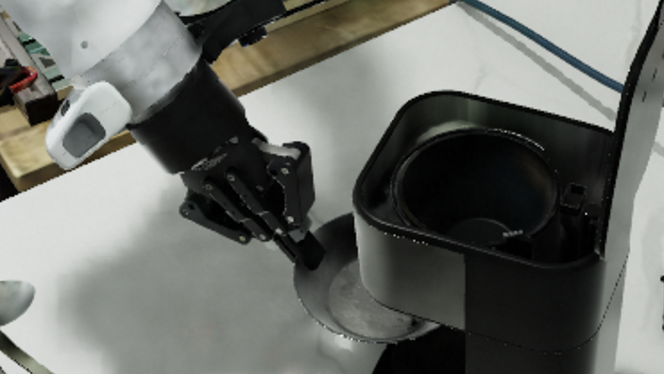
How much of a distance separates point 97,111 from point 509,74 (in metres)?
0.53

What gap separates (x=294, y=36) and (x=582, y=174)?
807mm

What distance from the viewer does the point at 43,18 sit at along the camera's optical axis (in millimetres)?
1017

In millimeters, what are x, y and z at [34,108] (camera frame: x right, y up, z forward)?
(-330, 87, 1701)

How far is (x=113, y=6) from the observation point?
3.360ft

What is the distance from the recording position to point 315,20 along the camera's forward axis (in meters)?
1.83

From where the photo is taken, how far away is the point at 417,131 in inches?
41.89

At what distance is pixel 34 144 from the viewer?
1.70m

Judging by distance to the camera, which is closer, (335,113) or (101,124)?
(101,124)

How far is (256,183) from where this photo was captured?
1092 mm

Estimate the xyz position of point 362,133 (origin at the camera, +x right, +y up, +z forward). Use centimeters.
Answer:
(2.8, 5.0, 140.3)

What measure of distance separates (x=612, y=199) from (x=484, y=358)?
18.5 centimetres

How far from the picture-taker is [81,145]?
104.8 cm

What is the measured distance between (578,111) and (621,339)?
0.903 ft

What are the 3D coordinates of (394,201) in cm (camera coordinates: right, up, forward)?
(4.1, -0.9, 100.4)

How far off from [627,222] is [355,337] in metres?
0.22

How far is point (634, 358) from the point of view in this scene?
1199 millimetres

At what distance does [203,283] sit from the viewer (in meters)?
1.28

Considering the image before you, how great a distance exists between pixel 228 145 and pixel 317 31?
75.9 cm
